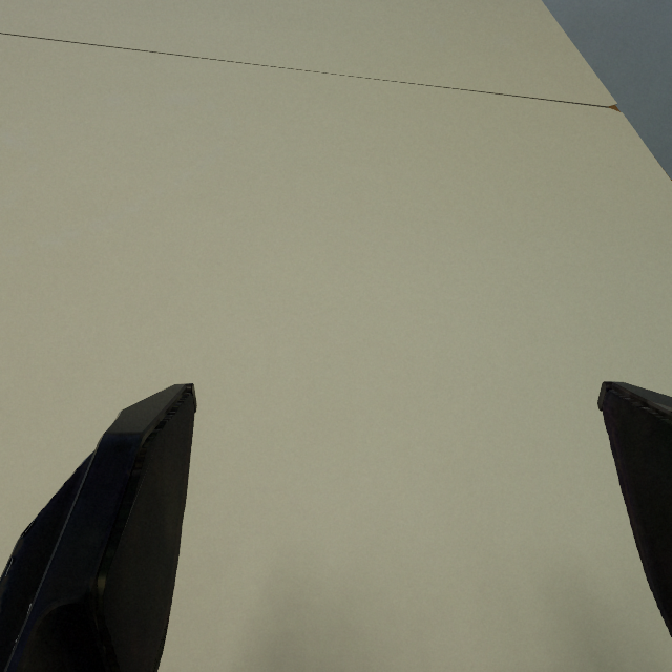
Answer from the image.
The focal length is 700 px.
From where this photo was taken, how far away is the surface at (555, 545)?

8.9 in.

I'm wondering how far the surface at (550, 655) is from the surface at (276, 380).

5.2 in.

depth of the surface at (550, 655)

7.8 in.

